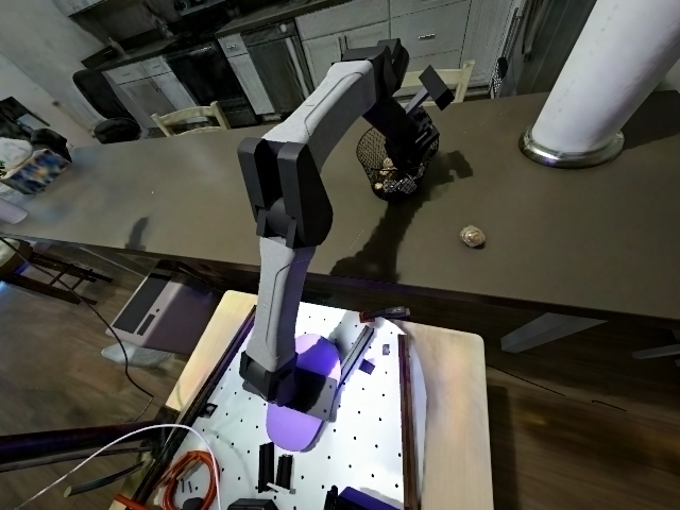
- Depth to the silver paper towel holder @ <591, 156>, please. I need it in meters.
= 0.449
- Given 2.7 m, is the patterned box @ <41, 164> nearer the camera than that? Return a boolean.
= True
- what depth is the surface at <334, 379> at
I need it in meters.
= 0.433
